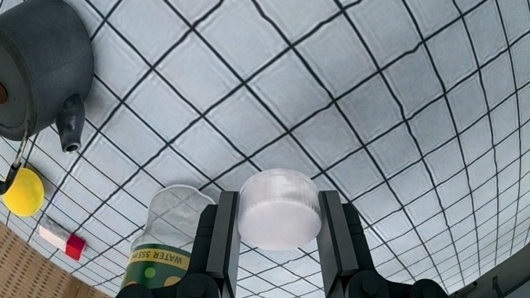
Tell me which way, left or right, the TCP should go for the black kettle at column 29, row 31. Answer in a sentence. -> I'd say left.
How far ahead of the fingertips is the black kettle at column 29, row 31, measured along the gripper's pointing direction? A rough figure will do. Tell me briefly. -> Something like 5 cm.
